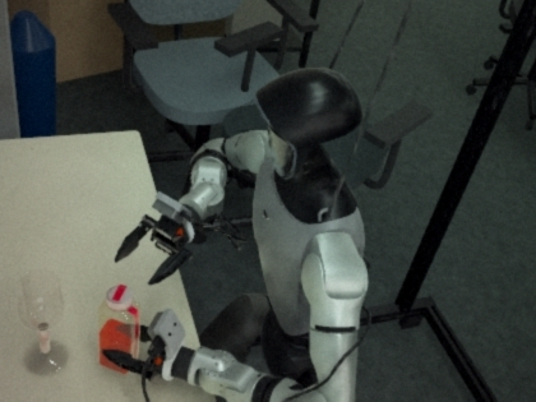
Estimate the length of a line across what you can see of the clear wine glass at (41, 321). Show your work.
Real size ≈ 5.4 cm
Edges: (22, 323), (61, 320)
Size in the image = √((61 − 22)² + (323 − 320)²) = 39 px
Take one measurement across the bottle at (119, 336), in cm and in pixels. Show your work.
Real size ≈ 6.1 cm
Edges: (98, 336), (138, 336)
Size in the image = 138 − 98 = 40 px
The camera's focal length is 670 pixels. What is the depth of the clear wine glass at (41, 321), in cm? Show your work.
Distance = focal length × real size / size in the image = 670 × 5.4 / 39 = 92.8 cm
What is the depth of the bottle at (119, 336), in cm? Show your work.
Distance = focal length × real size / size in the image = 670 × 6.1 / 40 = 102.2 cm
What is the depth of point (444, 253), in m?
2.548
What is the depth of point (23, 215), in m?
1.288
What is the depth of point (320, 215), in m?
0.937
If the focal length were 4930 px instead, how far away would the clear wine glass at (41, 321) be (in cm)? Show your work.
Distance = focal length × real size / size in the image = 4930 × 5.4 / 39 = 682.6 cm
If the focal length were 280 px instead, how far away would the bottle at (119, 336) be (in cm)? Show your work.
Distance = focal length × real size / size in the image = 280 × 6.1 / 40 = 42.7 cm
